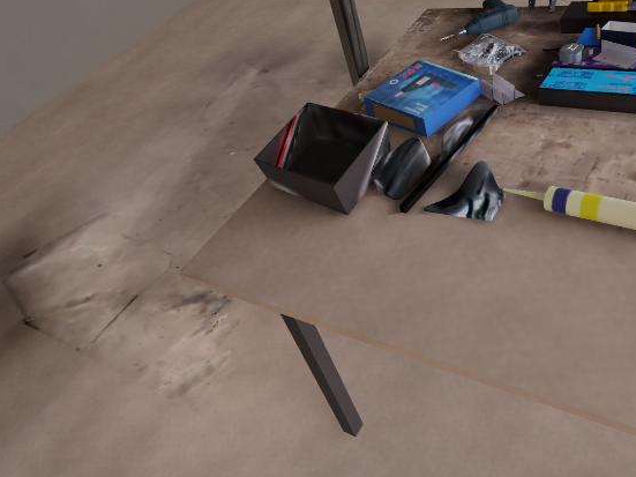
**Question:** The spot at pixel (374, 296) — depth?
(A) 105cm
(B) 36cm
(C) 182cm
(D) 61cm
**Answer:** (A) 105cm

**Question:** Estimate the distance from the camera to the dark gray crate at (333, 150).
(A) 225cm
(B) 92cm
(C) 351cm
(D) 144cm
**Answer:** (D) 144cm

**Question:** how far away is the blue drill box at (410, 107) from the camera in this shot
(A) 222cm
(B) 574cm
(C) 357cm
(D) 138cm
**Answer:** (D) 138cm

